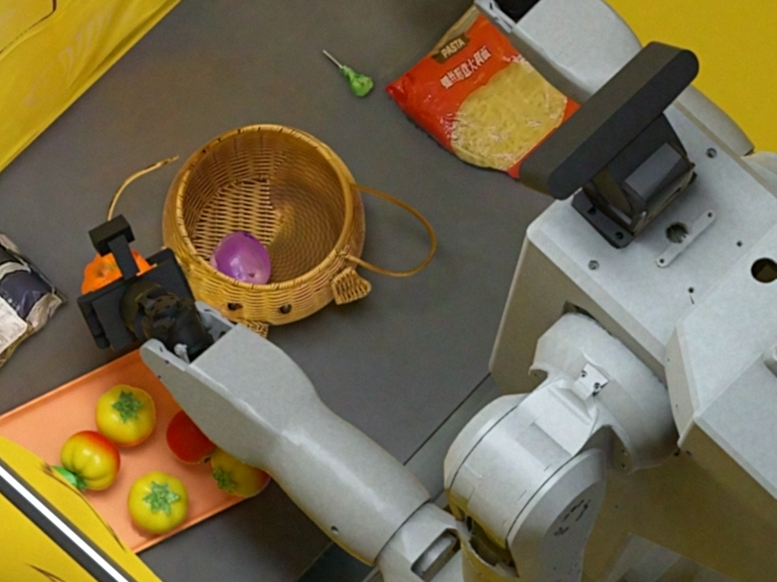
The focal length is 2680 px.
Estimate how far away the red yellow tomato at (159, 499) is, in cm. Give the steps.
Actual size: about 7.2 cm
Edge pixels: (136, 524), (179, 480)
Size in pixels = sqrt((179 - 136)^2 + (524 - 480)^2) = 62 px
Depth = focal length * actual size / size in pixels = 2680 * 7.2 / 62 = 311.2 cm
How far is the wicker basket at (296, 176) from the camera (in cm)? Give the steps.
Actual size: about 26.1 cm
Edge pixels: (182, 165), (362, 296)
Size in pixels = sqrt((362 - 182)^2 + (296 - 165)^2) = 223 px
Depth = focal length * actual size / size in pixels = 2680 * 26.1 / 223 = 313.7 cm
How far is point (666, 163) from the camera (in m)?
2.24
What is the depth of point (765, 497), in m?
2.17
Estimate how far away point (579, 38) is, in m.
2.88
